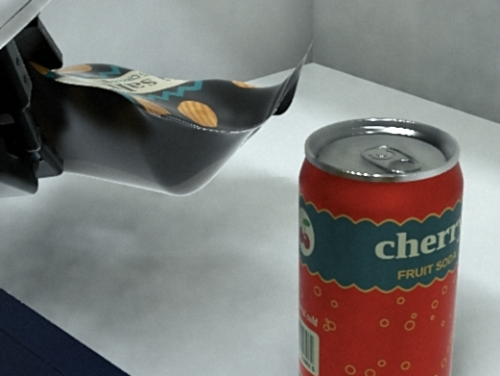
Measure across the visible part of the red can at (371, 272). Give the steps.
Actual size ≈ 5.6 cm
Opposite edges: (298, 272), (457, 272)
Apparent size = 457 - 298 = 159 px
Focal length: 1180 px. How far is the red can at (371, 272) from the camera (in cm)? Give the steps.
Depth = focal length × actual size / apparent size = 1180 × 5.6 / 159 = 41.6 cm
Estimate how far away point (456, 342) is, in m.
0.485
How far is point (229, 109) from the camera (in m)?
0.513
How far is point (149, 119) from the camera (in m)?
0.471
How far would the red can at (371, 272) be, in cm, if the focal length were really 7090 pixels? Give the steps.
Depth = focal length × actual size / apparent size = 7090 × 5.6 / 159 = 249.7 cm
